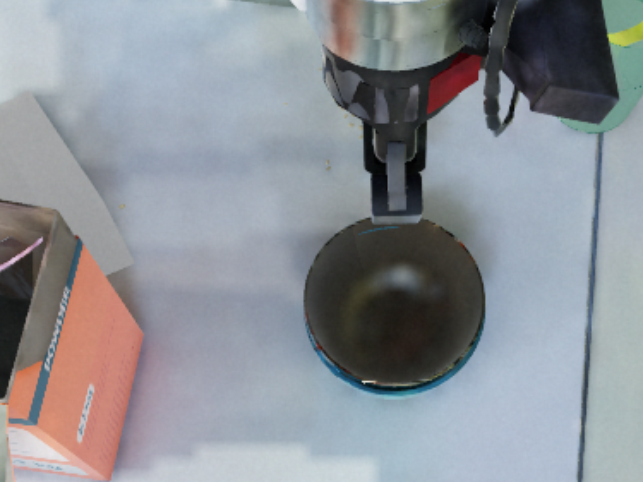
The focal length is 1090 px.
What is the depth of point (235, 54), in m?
0.832
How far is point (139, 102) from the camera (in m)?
0.815
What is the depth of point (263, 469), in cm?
72.3
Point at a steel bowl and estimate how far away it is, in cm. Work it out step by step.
Position in the image: (410, 325)
Edges: (303, 301), (484, 301)
Span in pixels = 484 - 303 = 181 px
Actual span: about 11.7 cm
Depth = focal length * actual span / span in pixels = 1090 * 11.7 / 181 = 70.5 cm
